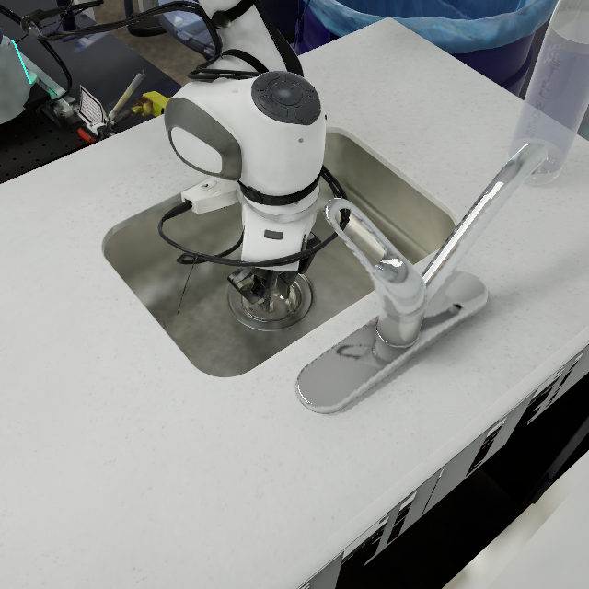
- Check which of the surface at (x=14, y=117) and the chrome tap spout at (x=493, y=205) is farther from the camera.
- The surface at (x=14, y=117).
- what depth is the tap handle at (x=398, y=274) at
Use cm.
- 63.7 centimeters.
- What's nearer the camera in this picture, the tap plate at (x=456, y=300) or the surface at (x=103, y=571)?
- The surface at (x=103, y=571).
